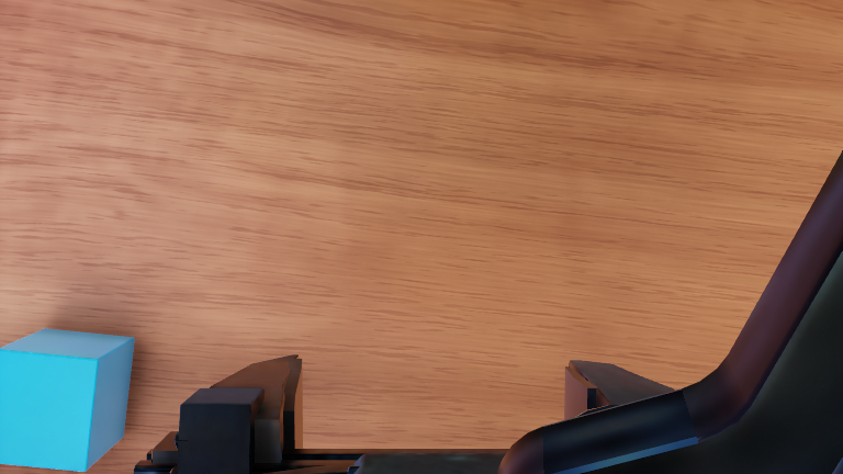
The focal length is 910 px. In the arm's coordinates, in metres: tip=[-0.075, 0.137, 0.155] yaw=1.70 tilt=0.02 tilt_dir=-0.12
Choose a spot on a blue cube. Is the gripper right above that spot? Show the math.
Blue cube: at (49, 397)
Going straight down, the gripper lands at: (433, 351)
Offset right in the image ≈ -0.098 m
Offset up in the image ≈ -0.005 m
Image right, in the arm's axes = (cos(yaw), sin(yaw)) = (cos(1.70), sin(1.70)) = (-0.129, 0.992)
Image up, in the arm's axes = (-sin(yaw), cos(yaw)) = (-0.992, -0.129)
Move = offset right × image right + offset up × image up = -0.098 × (-0.129, 0.992) + (-0.005) × (-0.992, -0.129) = (0.018, -0.097) m
New position = tip + move = (-0.075, 0.137) + (0.018, -0.097) = (-0.057, 0.040) m
Length of the move = √(0.018² + (-0.097)²) = 0.099 m
Lined up (within 0.02 m)? 0.099 ≥ 0.02, so no
